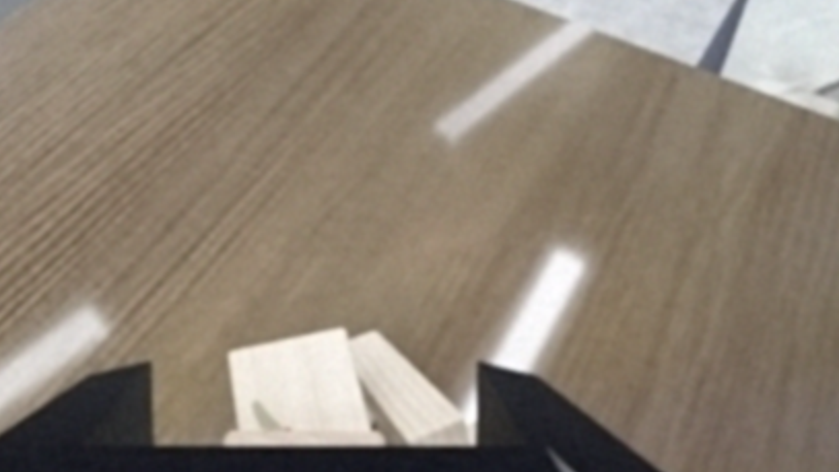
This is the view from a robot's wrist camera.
How far past the fingertips, in the pointing direction, is point (301, 382)?
5.3cm in the pointing direction.
I need to line up with point (301, 382). How far sideways?
Probably 0.5cm left.
